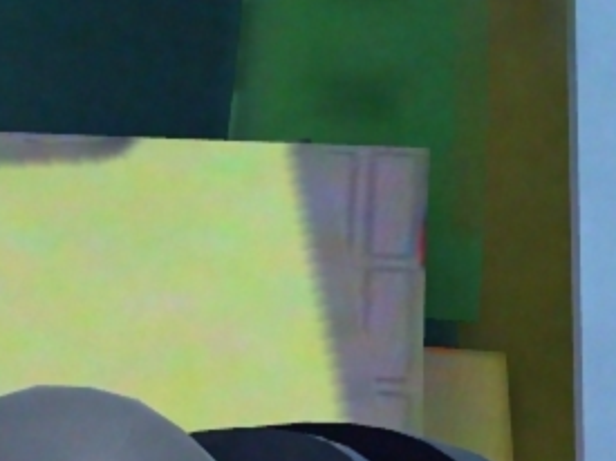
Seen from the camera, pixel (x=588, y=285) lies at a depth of 186.0 cm.
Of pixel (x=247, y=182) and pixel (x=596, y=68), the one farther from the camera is pixel (x=596, y=68).
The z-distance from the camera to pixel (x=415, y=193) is 58.6 cm.
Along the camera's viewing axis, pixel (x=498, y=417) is 57.2 cm out.
